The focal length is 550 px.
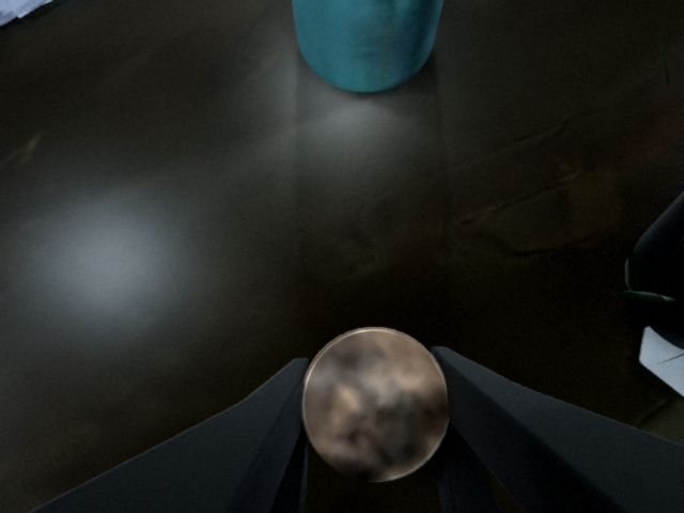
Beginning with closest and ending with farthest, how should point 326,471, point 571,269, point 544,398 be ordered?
1. point 544,398
2. point 326,471
3. point 571,269

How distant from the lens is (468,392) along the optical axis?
0.08 meters

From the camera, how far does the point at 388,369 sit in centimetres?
9.6

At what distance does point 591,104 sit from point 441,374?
225 mm

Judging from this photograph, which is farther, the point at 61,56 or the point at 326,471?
the point at 61,56

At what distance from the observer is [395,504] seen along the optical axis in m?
0.22

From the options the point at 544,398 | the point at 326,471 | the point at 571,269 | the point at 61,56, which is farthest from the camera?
the point at 61,56

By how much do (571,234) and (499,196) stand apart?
3.7 cm

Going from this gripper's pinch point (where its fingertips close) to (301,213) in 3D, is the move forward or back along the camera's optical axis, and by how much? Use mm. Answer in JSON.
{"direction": "forward", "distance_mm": 141}

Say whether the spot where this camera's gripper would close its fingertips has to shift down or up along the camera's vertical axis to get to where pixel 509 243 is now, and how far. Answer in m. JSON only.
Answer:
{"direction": "up", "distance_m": 0.032}

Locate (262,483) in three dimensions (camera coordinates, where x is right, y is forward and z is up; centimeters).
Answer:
(-0.9, 6.2, -2.6)

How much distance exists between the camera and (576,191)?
0.846 ft

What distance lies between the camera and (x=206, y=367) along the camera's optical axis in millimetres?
239

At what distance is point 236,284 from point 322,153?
75 millimetres

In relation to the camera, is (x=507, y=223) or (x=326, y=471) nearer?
(x=326, y=471)

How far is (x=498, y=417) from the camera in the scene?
0.225 feet

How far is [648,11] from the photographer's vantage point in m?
0.28

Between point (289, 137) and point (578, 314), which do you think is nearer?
point (578, 314)

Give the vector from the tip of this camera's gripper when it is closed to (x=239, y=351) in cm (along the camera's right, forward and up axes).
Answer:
(-5.0, 12.5, -1.5)

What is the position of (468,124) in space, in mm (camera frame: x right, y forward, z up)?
(62, 268, 64)

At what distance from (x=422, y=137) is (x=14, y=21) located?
22.0 cm

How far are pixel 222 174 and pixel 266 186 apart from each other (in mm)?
22

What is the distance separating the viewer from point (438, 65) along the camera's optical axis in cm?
27.6

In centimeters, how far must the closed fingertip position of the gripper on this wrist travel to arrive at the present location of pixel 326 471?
12.9

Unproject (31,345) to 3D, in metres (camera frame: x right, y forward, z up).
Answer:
(-0.137, 0.242, -0.039)

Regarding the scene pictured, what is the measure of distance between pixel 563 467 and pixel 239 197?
22.4cm

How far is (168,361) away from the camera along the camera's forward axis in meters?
0.24
